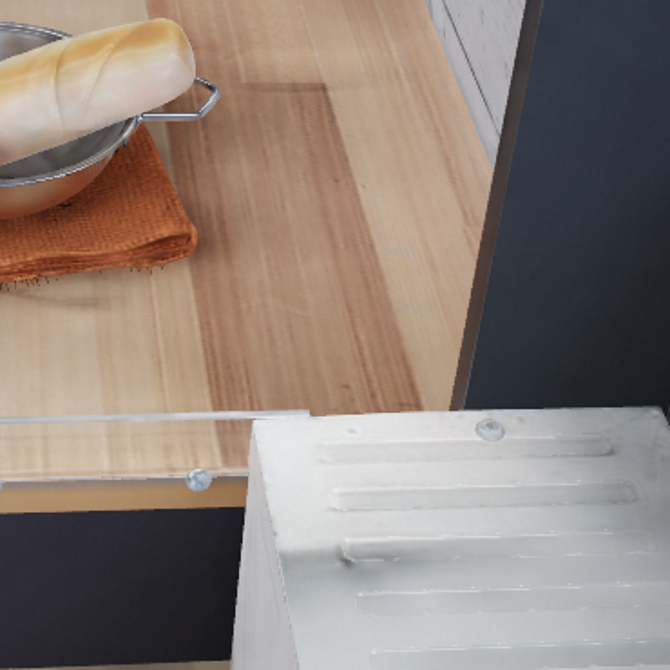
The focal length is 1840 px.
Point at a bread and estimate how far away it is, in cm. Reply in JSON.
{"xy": [147, 53], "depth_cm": 55.2}
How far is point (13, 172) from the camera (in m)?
0.59
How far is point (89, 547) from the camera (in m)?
0.51
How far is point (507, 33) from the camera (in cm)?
59.9
